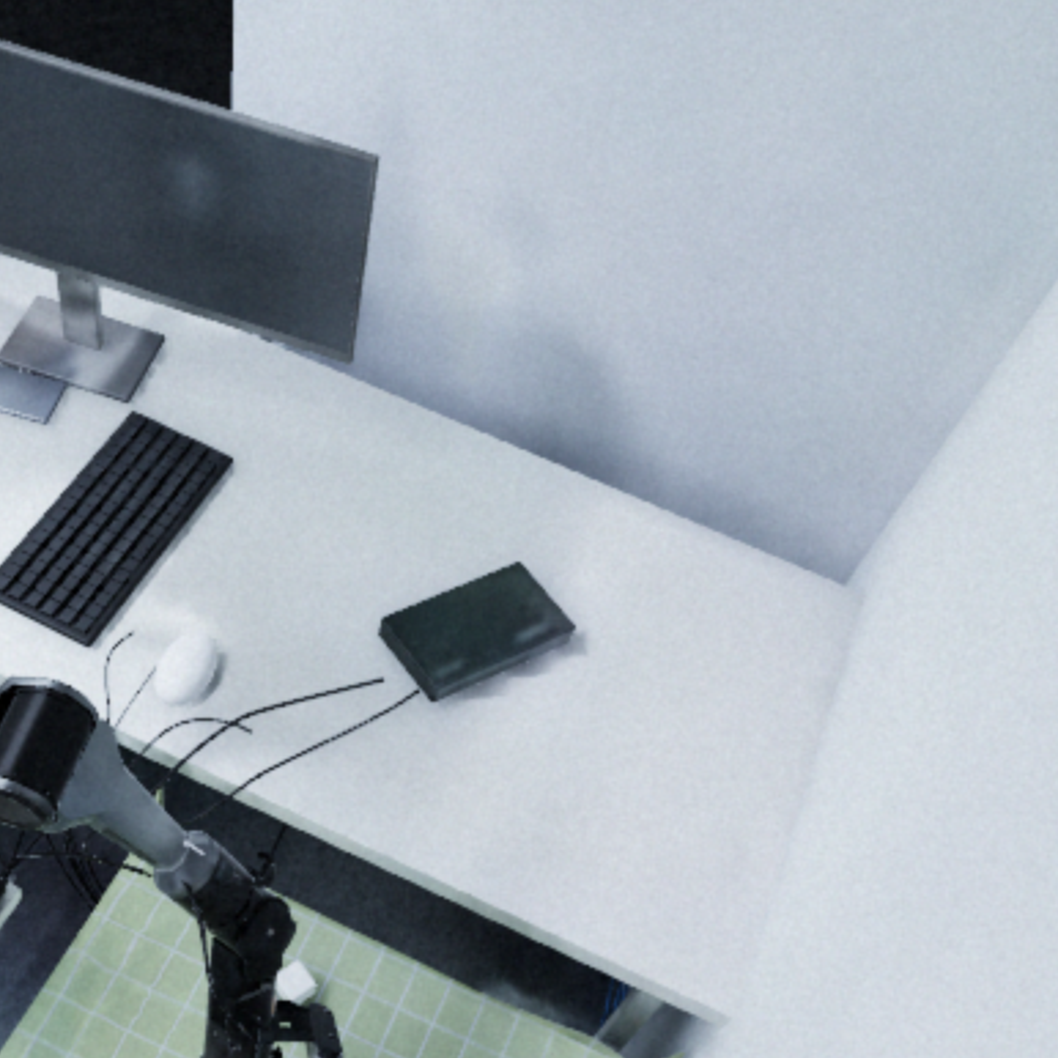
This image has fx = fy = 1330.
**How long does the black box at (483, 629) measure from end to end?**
20 cm.

